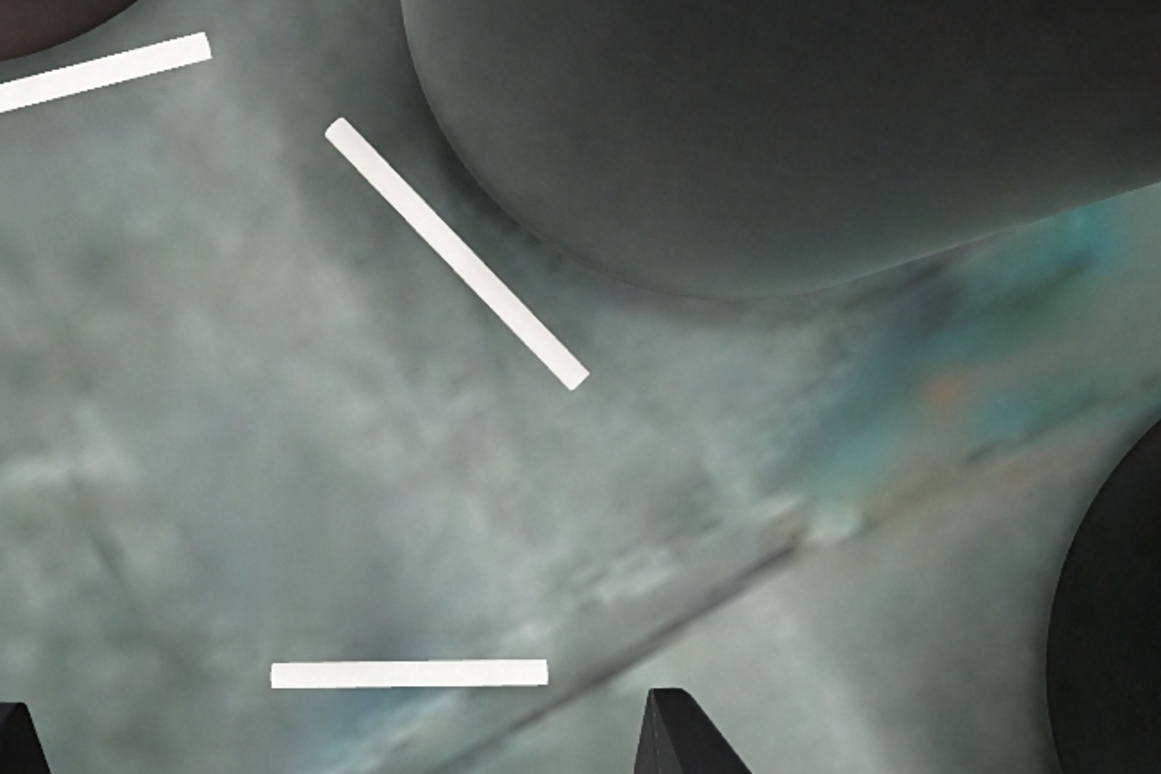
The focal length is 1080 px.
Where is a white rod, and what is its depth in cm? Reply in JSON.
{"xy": [526, 674], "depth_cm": 15.2}
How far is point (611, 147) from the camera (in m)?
0.095
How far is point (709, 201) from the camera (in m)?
0.096
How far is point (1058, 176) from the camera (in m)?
0.071
